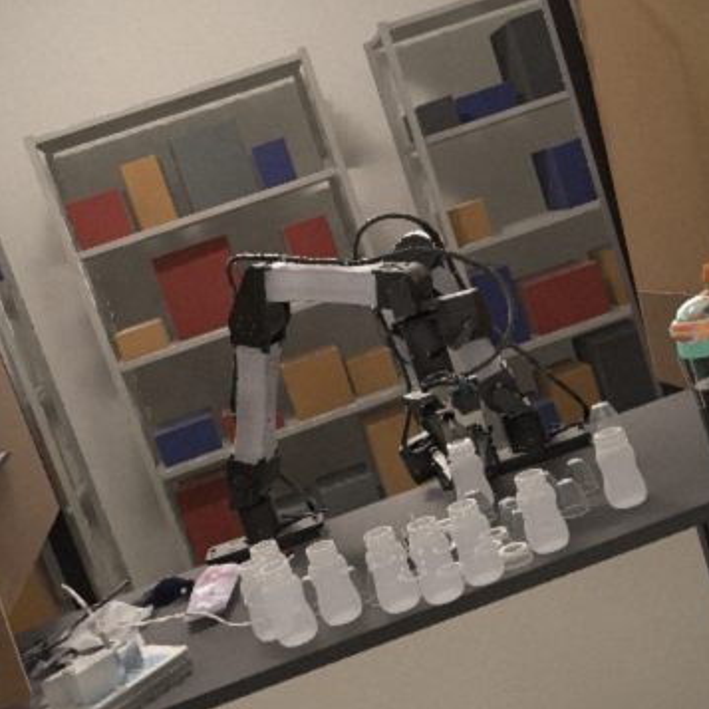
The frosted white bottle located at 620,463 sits 1.4 metres from the camera.
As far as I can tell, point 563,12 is 2.0 metres from the camera.
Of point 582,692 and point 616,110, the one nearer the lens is point 616,110.
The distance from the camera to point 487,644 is 3.0 metres.
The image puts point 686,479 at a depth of 1.5 metres.
